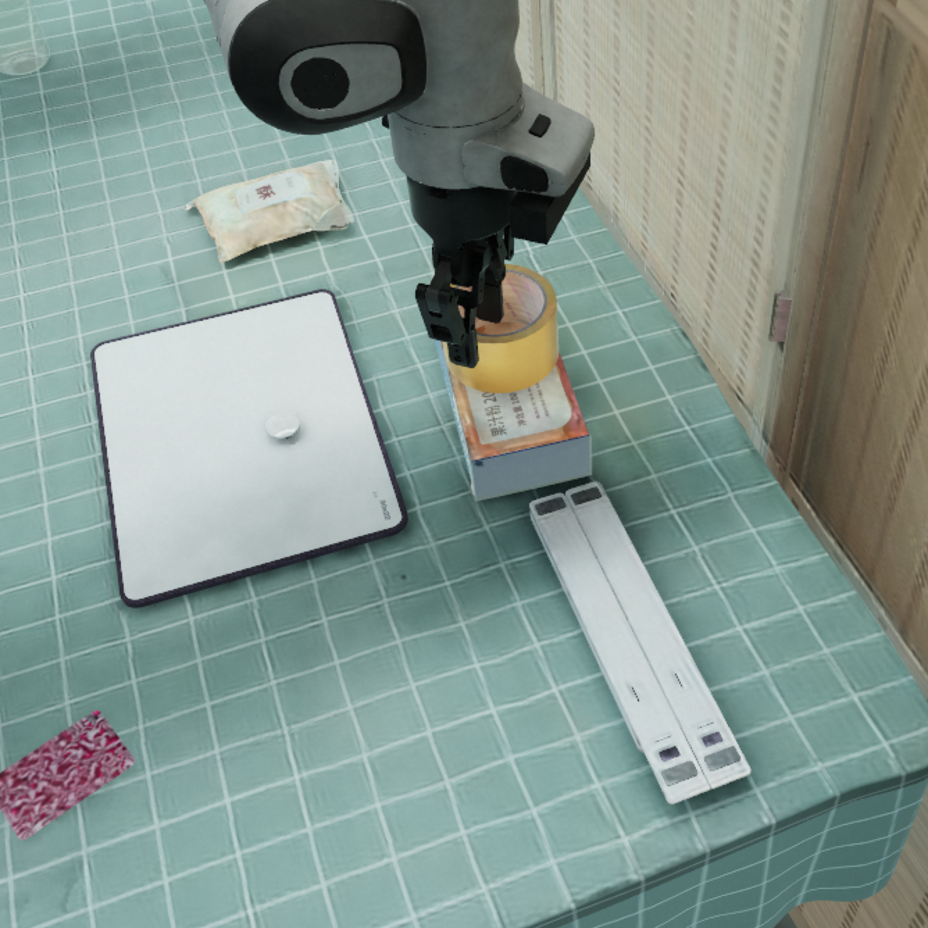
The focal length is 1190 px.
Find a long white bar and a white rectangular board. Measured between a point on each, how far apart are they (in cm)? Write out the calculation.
Long white bar: pixel (588, 539), depth: about 91.1 cm
White rectangular board: pixel (191, 510), depth: about 95.5 cm
Offset in the image plane: about 31.9 cm
Depth offset = 95.5 - 91.1 = 4.4 cm
Distance = sqrt(offset in the image plane^2 + depth offset^2) = sqrt(31.9^2 + 4.4^2) = 32.2 cm
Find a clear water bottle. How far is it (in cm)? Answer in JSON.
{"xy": [2, 36], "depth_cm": 131.9}
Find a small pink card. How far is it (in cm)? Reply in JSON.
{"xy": [64, 786], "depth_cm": 81.6}
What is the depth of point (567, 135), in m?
0.762
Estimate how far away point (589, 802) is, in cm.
79.8
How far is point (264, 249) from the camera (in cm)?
116.3
